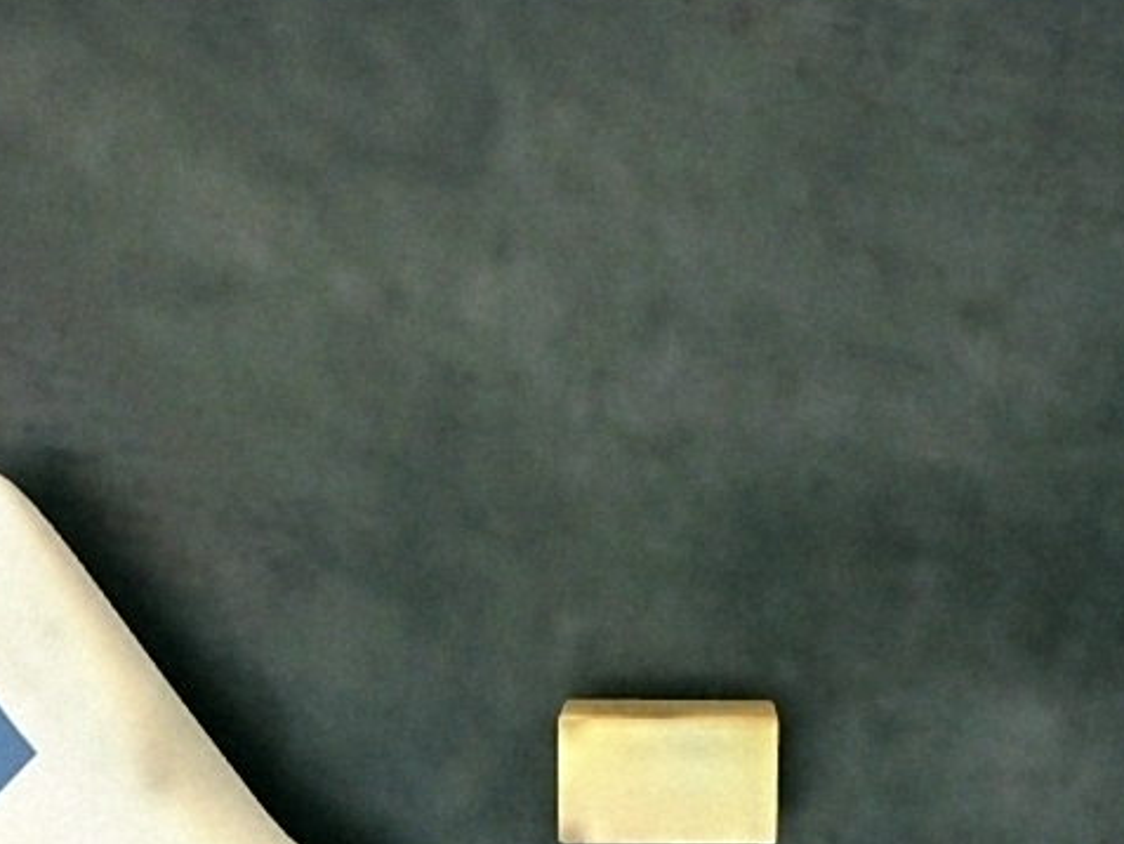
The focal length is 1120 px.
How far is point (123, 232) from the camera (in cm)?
21.3
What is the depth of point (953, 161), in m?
0.21
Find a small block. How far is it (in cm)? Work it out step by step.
Position in the image: (698, 786)
Edges: (558, 772), (777, 772)
Size in pixels = 777 − 558 = 219 px
Real size ≈ 4.1 cm
Depth = focal length × real size / size in pixels = 1120 × 4.1 / 219 = 21.0 cm
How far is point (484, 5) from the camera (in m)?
0.21
